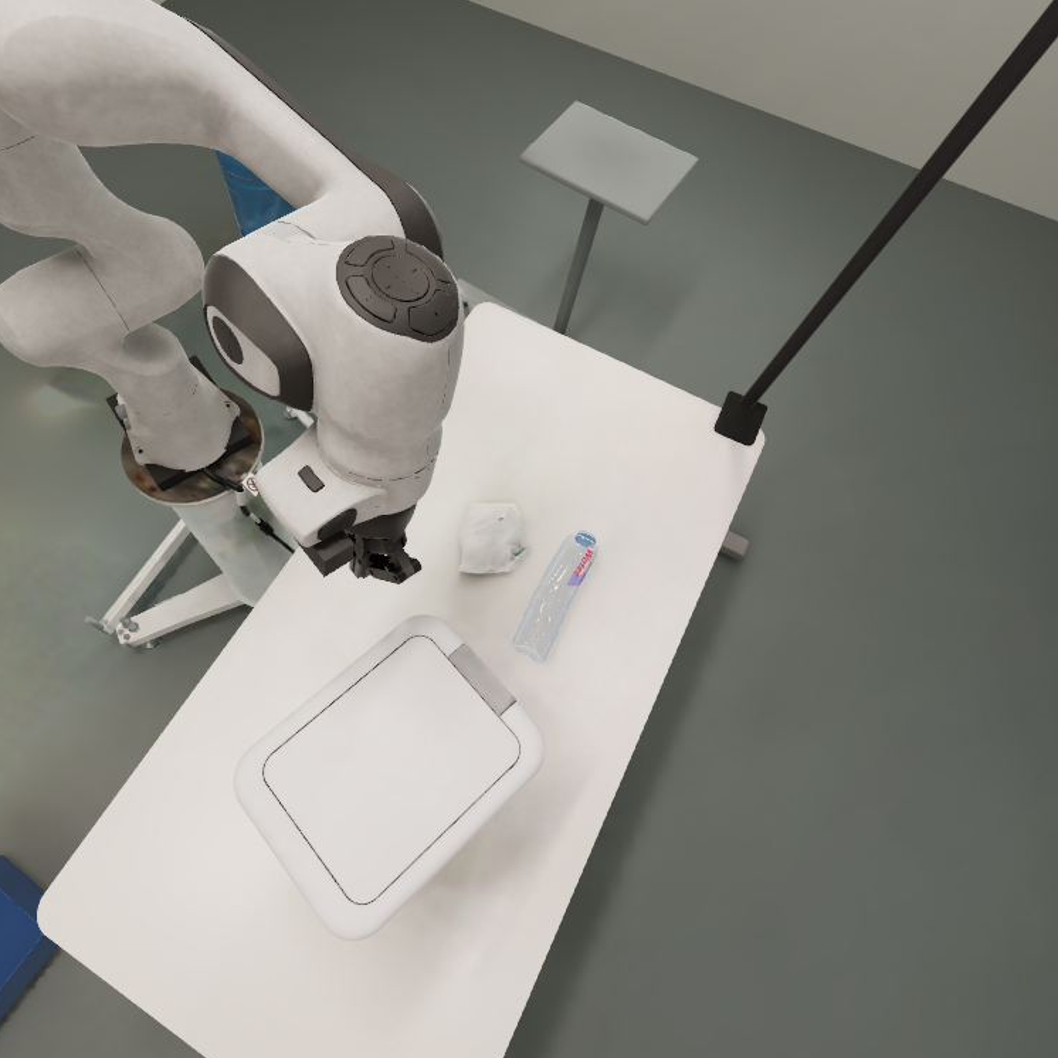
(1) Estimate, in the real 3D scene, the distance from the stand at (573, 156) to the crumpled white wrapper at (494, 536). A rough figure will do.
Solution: About 101cm apart.
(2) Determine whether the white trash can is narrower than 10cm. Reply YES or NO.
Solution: NO.
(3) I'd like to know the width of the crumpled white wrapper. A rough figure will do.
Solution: Close to 10cm.
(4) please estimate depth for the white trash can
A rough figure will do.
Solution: Estimated at 58cm.
